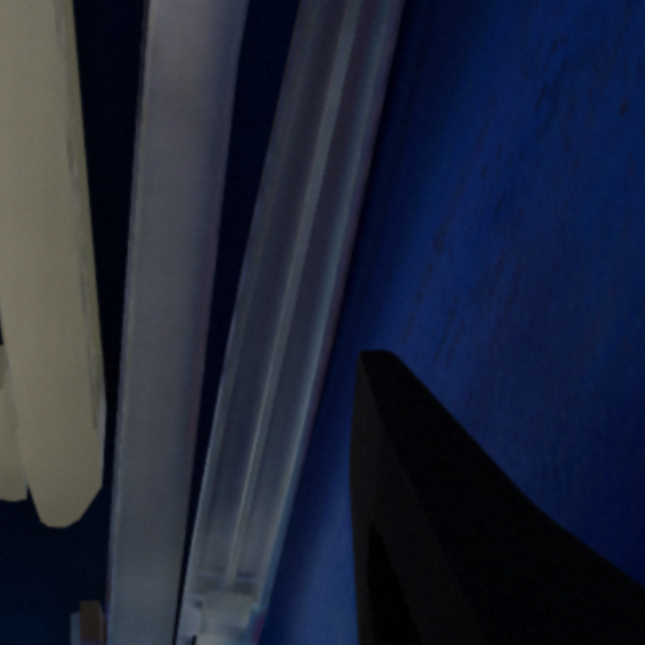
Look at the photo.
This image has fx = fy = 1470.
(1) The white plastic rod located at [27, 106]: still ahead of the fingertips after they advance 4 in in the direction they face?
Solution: No.
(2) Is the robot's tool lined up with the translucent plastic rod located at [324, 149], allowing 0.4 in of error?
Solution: No.
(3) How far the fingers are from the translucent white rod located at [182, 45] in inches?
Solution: 2.4
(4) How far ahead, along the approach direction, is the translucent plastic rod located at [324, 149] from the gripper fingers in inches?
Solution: 2.6
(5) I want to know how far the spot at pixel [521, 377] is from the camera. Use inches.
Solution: 6.8
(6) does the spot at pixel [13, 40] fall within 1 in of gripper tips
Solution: No.
